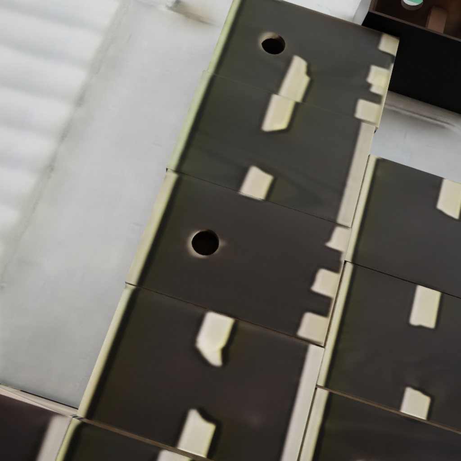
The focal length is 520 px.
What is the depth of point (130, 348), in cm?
51.7
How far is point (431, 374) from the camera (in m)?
0.54
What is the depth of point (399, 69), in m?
0.71
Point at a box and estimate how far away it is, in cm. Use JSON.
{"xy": [268, 31], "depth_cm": 64.1}
